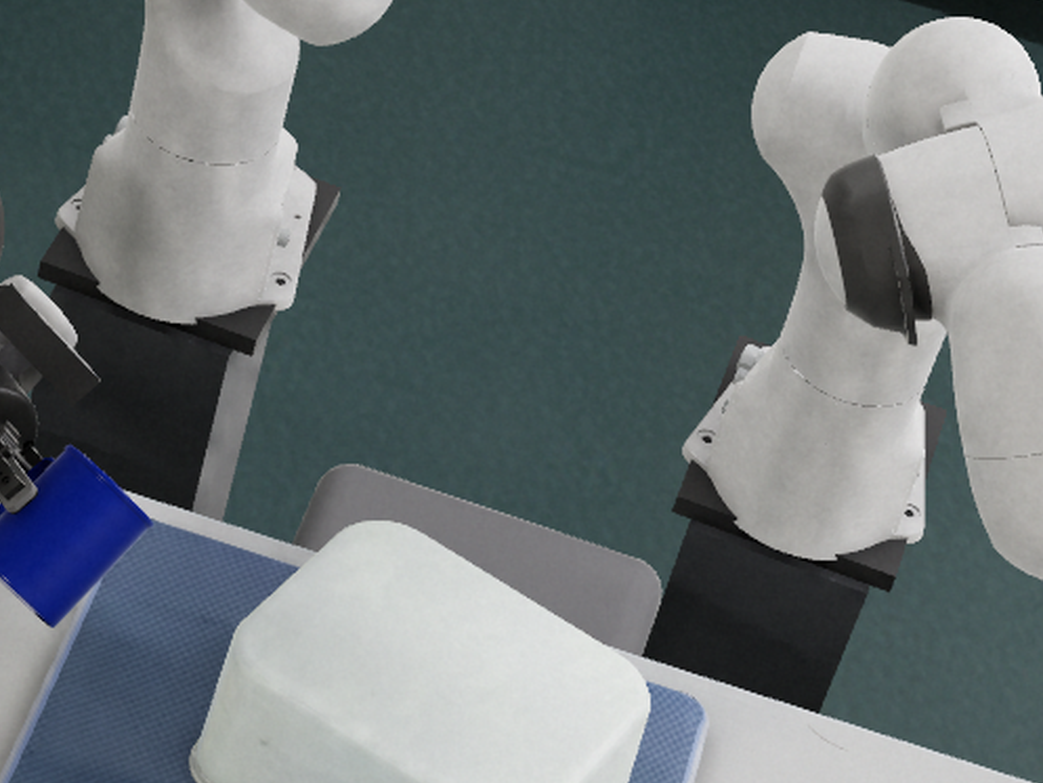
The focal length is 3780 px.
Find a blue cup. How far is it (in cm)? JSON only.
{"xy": [66, 523], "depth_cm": 230.3}
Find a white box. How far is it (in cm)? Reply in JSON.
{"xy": [433, 750], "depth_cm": 235.0}
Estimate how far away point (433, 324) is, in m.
4.05
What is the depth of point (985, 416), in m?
2.18
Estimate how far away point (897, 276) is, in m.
2.22
